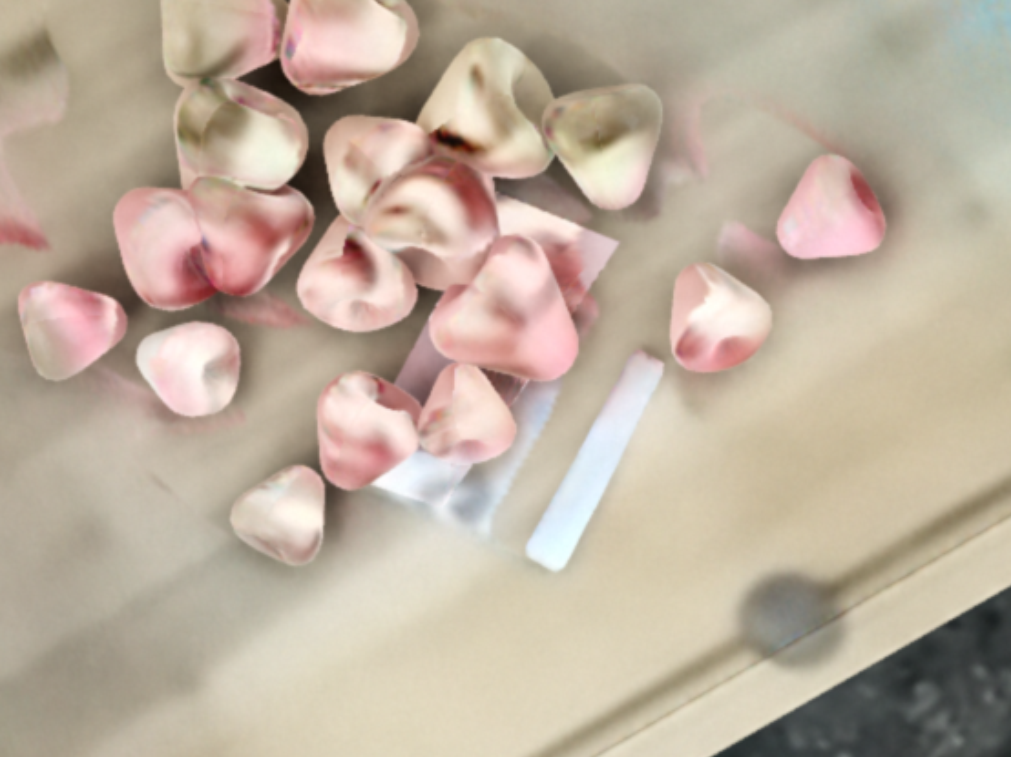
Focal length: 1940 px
Side to side, the width of the fruit at column 261, row 522 is about 3 cm.
